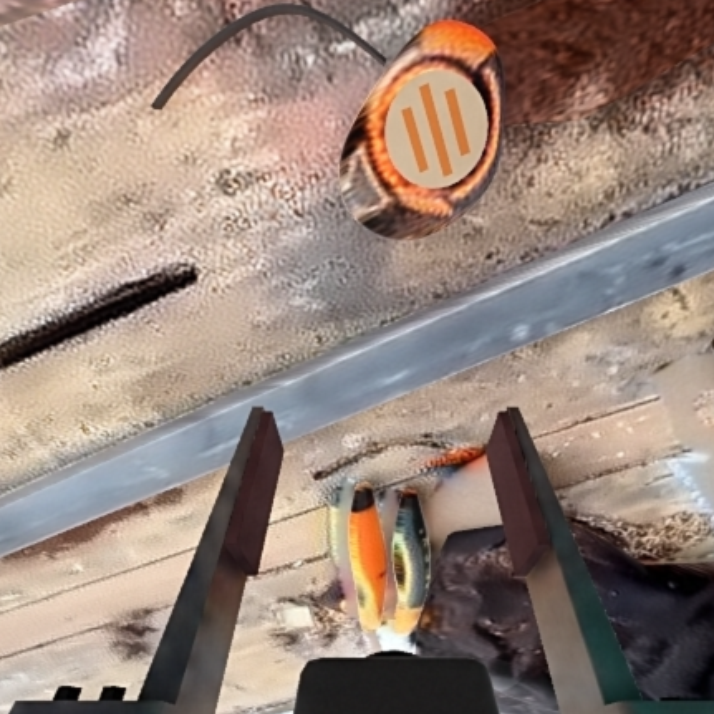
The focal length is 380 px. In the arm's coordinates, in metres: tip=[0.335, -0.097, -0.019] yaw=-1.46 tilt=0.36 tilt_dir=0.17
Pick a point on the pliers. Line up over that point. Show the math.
Pliers: at (413, 595)
Spot straight below the gripper: (386, 349)
Error right in the picture ≈ 0.021 m
Error up in the picture ≈ -0.195 m
Picture right, in the arm's axes = (cos(yaw), sin(yaw)) = (cos(-1.46), sin(-1.46)) = (0.111, -0.994)
Picture up, in the arm's axes = (-sin(yaw), cos(yaw)) = (0.994, 0.111)
Move = error right × picture right + error up × picture up = 0.021 × (0.111, -0.994) + (-0.195) × (0.994, 0.111) = (-0.191, -0.043) m
New position = tip + move = (0.335, -0.097) + (-0.191, -0.043) = (0.144, -0.140) m
Length of the move = √((-0.191)² + (-0.043)²) = 0.196 m
Lined up to begin with (within 0.02 m)? 0.196 ≥ 0.02, so no
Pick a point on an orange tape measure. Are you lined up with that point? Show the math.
Orange tape measure: at (456, 115)
Spot straight below the gripper: (386, 349)
Error right in the picture ≈ 0.027 m
Error up in the picture ≈ 0.106 m
Picture right, in the arm's axes = (cos(yaw), sin(yaw)) = (cos(-1.46), sin(-1.46)) = (0.111, -0.994)
Picture up, in the arm's axes = (-sin(yaw), cos(yaw)) = (0.994, 0.111)
Move = error right × picture right + error up × picture up = 0.027 × (0.111, -0.994) + 0.106 × (0.994, 0.111) = (0.108, -0.015) m
New position = tip + move = (0.335, -0.097) + (0.108, -0.015) = (0.443, -0.112) m
Length of the move = √(0.108² + (-0.015)²) = 0.109 m
Lined up (within 0.02 m)? 0.109 ≥ 0.02, so no
